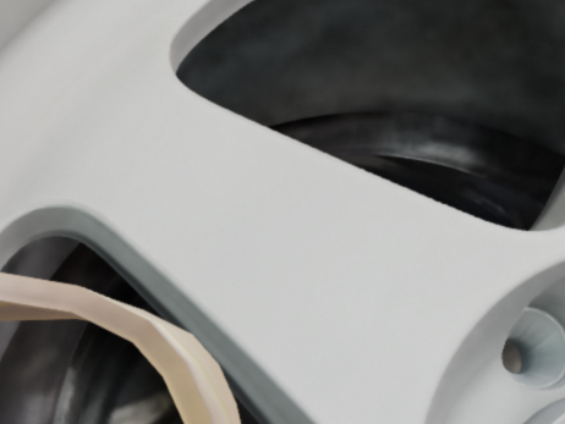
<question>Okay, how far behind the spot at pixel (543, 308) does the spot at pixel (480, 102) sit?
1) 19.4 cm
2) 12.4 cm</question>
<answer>1</answer>
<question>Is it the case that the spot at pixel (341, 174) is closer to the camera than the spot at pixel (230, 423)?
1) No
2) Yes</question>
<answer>1</answer>
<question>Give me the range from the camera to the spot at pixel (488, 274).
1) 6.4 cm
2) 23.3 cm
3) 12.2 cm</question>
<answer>2</answer>
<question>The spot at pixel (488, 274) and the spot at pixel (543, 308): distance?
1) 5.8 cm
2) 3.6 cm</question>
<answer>1</answer>
